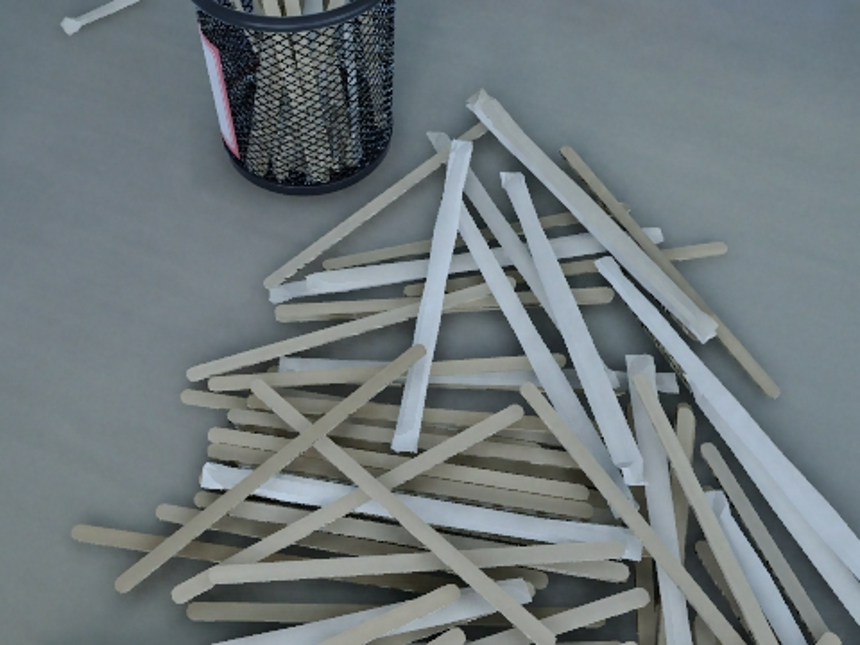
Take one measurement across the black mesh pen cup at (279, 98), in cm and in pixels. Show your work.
Physical size ~ 7.7 cm
Opposite edges: (215, 98), (392, 98)
Size in the image = 392 - 215 = 177 px
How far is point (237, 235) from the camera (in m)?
0.35
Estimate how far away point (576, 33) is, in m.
0.41
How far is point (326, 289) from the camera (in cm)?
32.9
